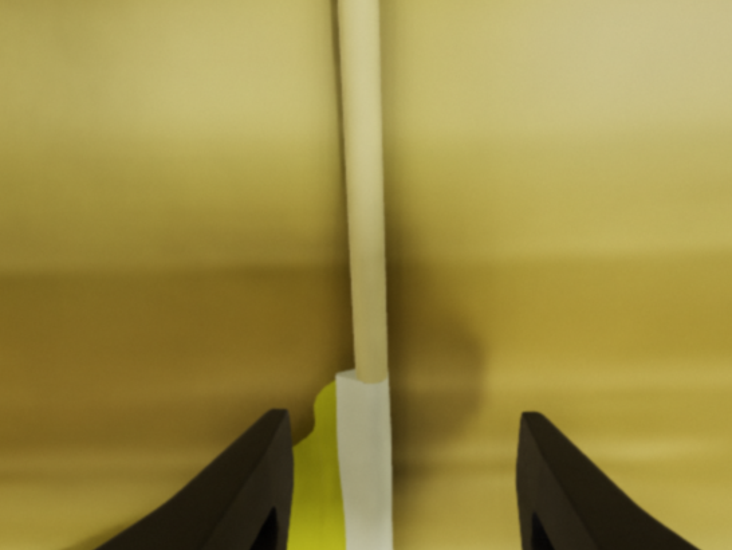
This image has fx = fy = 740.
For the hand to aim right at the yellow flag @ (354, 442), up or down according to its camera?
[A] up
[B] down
[B]
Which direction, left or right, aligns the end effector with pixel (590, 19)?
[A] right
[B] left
[A]
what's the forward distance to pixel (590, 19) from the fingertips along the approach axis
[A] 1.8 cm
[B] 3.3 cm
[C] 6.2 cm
[A]
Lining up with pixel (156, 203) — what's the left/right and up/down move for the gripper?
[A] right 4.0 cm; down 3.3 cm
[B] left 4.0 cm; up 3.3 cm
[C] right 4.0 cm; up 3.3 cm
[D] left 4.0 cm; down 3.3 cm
[B]
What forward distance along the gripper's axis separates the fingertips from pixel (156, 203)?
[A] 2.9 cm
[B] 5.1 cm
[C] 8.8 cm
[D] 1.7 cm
[D]
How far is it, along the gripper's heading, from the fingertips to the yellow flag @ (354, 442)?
1.1 cm
